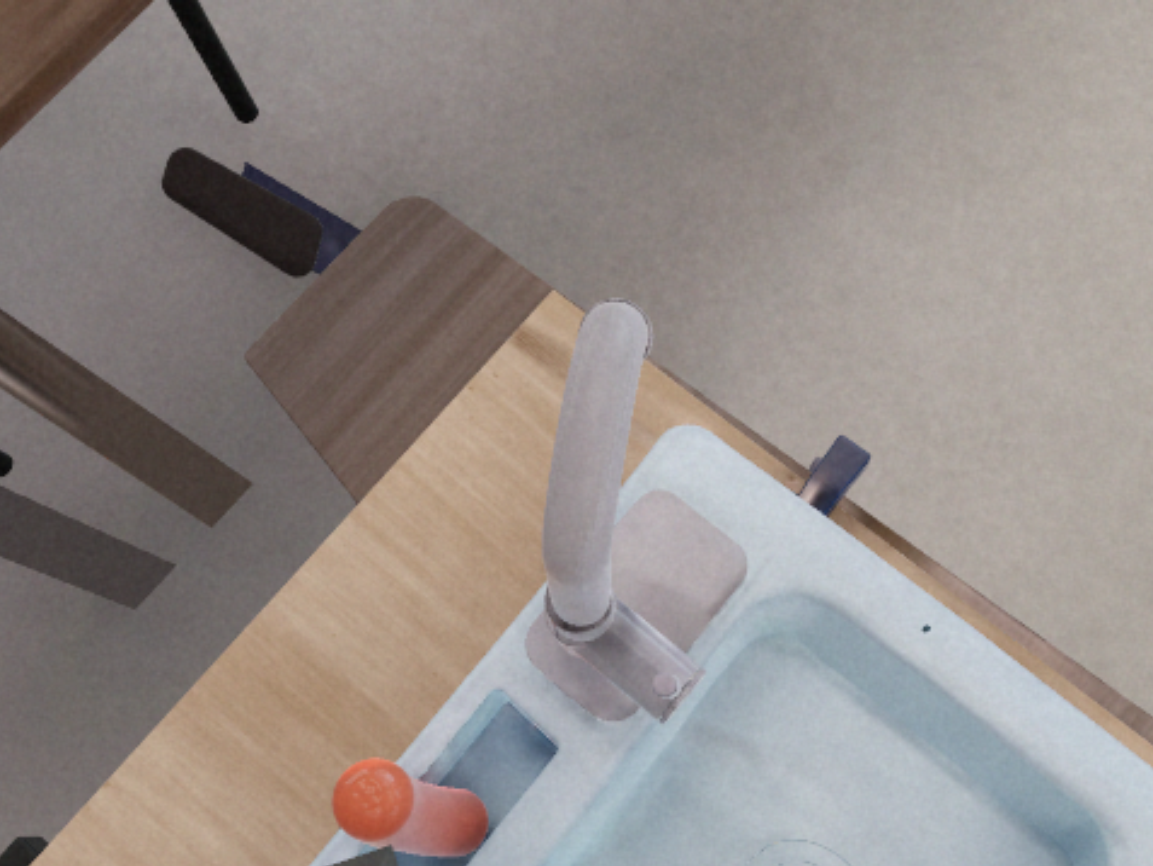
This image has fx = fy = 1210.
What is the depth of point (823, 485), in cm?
53.3
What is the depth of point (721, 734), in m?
0.52
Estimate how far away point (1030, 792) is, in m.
0.48
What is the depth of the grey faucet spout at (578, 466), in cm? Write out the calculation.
Actual size ≈ 2.0 cm
Opposite edges: (551, 463), (623, 472)
Size in the image = √((623 - 551)² + (472 - 463)²) = 73 px
Depth = focal length · actual size / size in the image = 1210 · 2.0 / 73 = 33.2 cm
